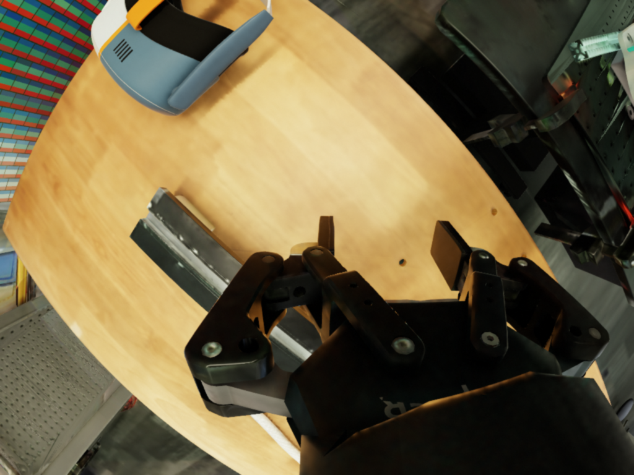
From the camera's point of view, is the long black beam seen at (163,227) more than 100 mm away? Yes.
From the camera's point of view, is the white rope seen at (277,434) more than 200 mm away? Yes.
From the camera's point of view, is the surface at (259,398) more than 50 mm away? Yes.
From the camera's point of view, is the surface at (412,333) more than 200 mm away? No.
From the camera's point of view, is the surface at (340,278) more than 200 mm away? No.
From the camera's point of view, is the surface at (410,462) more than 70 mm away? No.
